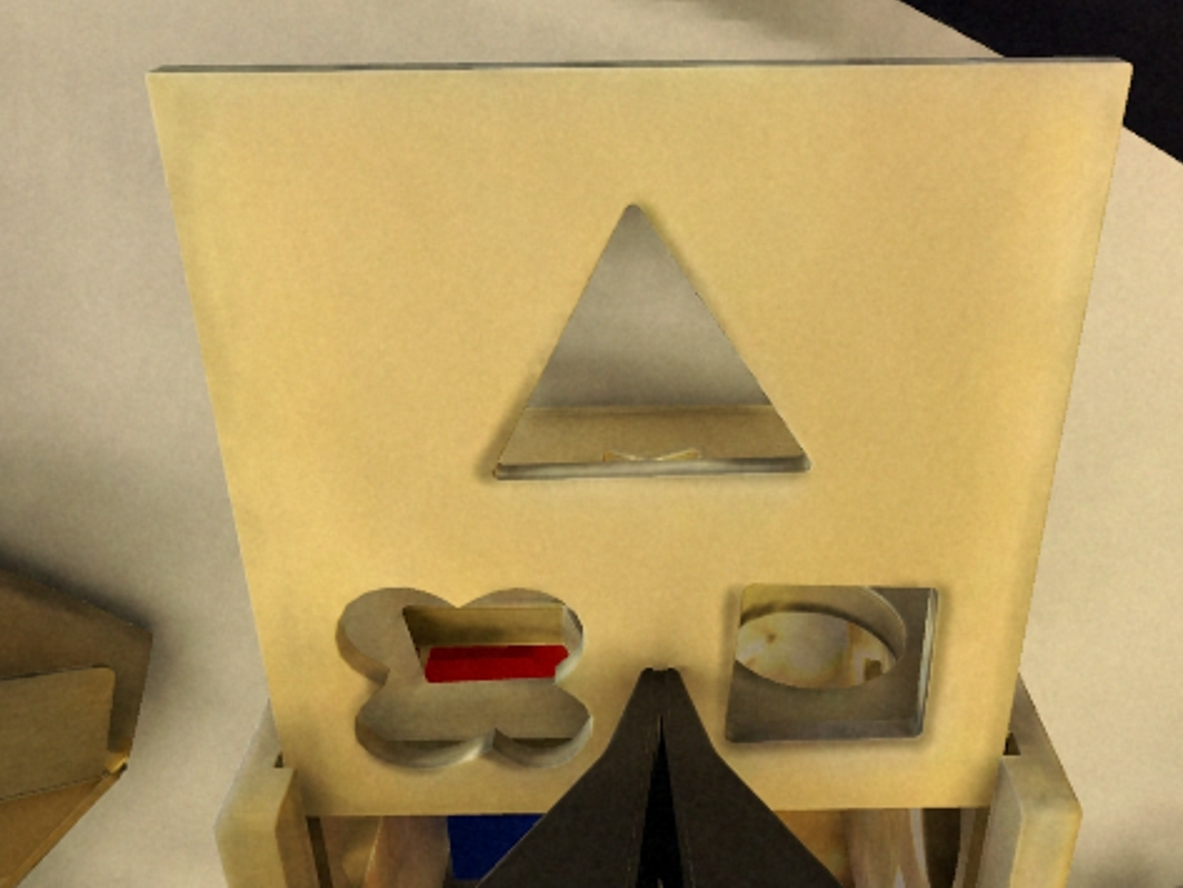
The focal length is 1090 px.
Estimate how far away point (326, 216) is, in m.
0.14
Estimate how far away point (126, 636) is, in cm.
32.2
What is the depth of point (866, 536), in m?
0.17
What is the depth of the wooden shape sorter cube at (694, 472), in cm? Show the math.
Actual span: about 12.2 cm
Edge pixels: (225, 472), (1054, 472)
Span in the image = 1054 - 225 = 829 px
Depth = focal length * actual span / span in the image = 1090 * 12.2 / 829 = 16.0 cm
